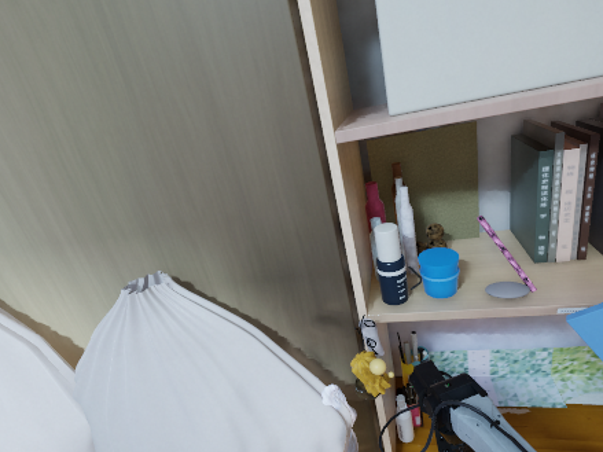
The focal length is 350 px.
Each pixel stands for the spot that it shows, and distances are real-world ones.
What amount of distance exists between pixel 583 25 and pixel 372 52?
380mm

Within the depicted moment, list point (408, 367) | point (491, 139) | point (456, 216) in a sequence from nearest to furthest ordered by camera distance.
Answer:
point (491, 139)
point (456, 216)
point (408, 367)

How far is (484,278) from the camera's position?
26.09 inches

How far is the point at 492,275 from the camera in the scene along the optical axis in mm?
664

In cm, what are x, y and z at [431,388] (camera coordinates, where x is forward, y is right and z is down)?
(54.2, 21.1, 25.9)

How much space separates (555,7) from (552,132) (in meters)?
0.21

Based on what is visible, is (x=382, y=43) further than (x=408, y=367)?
No

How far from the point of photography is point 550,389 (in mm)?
907

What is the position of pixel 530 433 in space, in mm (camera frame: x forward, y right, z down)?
(818, 568, 509)

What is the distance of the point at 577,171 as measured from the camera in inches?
23.00

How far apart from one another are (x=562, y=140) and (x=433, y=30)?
0.30 meters

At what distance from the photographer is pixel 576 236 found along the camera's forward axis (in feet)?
2.08

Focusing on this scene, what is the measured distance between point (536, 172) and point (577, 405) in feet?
2.20

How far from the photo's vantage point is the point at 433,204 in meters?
0.81

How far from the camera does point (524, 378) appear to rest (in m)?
0.96

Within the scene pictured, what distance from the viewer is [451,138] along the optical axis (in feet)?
2.43

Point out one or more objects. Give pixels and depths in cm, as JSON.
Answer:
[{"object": "book", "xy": [574, 157], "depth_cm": 57.7}]
